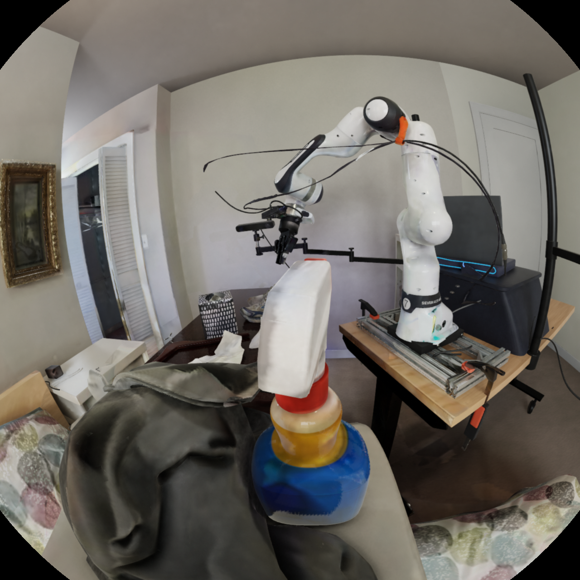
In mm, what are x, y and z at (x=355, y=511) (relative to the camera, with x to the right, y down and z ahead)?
(64, 217, 173)

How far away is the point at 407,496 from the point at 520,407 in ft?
3.36

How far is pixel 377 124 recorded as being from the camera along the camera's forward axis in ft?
1.78

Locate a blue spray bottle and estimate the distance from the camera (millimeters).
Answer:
(310,466), 137 millimeters

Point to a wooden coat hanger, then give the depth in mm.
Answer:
(172,348), 726 mm

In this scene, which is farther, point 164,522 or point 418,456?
point 418,456

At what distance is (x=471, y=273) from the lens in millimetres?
710

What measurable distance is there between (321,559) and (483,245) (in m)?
0.94

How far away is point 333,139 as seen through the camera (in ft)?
2.23

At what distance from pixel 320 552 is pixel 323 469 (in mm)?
102

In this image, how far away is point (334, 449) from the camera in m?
0.14

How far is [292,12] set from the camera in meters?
0.82

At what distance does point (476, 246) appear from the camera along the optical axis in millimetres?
718

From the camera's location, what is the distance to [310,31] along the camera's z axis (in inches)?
40.31

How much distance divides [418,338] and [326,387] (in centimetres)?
63.8

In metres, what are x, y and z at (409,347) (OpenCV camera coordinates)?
(0.355, 0.170, 0.675)

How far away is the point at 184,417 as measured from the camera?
0.15 meters

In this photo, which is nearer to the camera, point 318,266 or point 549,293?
point 318,266

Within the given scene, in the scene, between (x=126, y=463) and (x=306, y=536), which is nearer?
(x=126, y=463)
